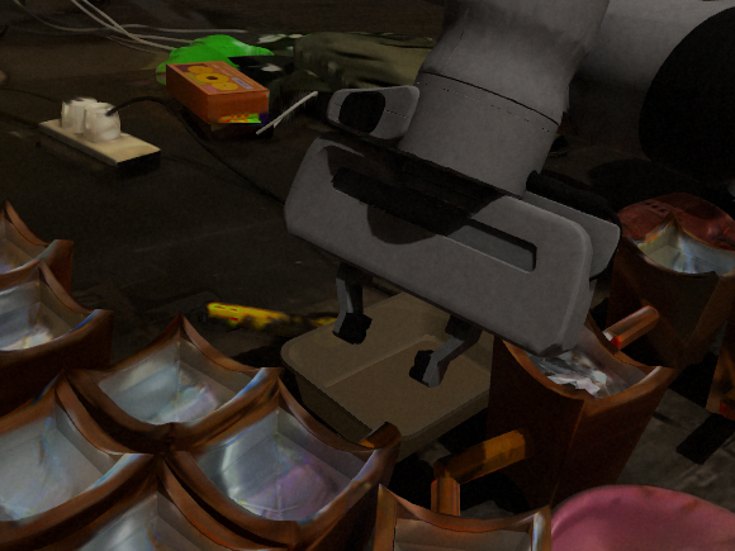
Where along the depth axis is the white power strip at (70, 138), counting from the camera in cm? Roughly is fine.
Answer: ~98 cm
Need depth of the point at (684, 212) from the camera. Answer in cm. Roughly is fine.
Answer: ~90 cm
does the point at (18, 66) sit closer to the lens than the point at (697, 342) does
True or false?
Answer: false
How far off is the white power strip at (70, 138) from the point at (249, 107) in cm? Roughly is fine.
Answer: ~26 cm
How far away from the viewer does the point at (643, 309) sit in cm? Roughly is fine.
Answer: ~68 cm
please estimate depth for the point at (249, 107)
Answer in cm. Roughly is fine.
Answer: ~112 cm
